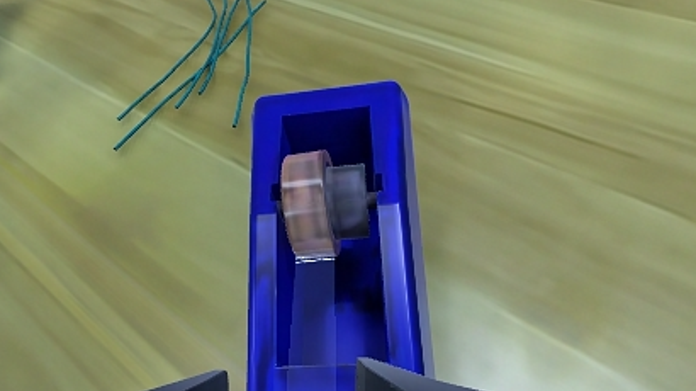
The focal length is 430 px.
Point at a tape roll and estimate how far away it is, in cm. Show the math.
Location: (316, 208)
Edges: (320, 151), (335, 256)
Apparent size = √((335 − 320)² + (256 − 151)²) = 106 px
True size ≈ 3.3 cm
Distance from the camera = focal length × true size ÷ apparent size = 430 × 3.3 ÷ 106 = 13.4 cm
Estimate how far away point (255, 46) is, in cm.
29.7
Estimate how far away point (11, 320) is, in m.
0.209
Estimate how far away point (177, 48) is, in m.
0.310
